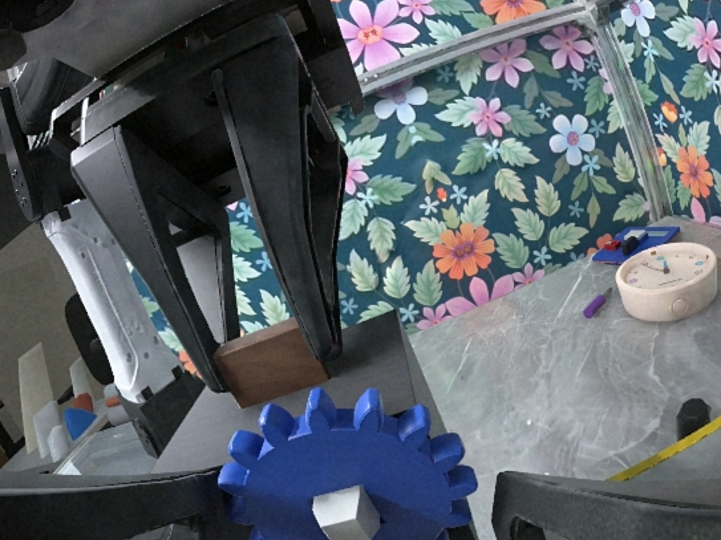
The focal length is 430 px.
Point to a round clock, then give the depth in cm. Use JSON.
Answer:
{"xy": [685, 276], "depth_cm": 37.4}

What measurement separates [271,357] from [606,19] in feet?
2.51

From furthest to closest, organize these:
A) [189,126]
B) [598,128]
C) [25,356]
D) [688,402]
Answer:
[25,356], [598,128], [688,402], [189,126]

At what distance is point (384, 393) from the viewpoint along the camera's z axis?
0.09m

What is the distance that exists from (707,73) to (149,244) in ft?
2.15

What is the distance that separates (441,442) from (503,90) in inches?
26.93

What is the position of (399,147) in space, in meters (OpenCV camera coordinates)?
(0.061, -0.195, 0.664)

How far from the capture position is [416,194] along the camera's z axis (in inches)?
26.87

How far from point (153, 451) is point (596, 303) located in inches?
20.70

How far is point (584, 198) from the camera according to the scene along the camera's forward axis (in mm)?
675

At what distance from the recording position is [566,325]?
47.1 centimetres

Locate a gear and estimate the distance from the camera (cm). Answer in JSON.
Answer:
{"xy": [271, 467], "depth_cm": 7.3}

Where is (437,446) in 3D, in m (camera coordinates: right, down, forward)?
(0.014, 0.033, 0.075)

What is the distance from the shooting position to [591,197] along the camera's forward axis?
674mm

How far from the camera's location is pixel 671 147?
1.848 ft

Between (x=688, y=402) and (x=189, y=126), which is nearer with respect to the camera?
(x=189, y=126)

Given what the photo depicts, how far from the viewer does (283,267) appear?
101mm

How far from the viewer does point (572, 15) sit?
0.56m

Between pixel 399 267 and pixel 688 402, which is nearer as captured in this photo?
pixel 688 402
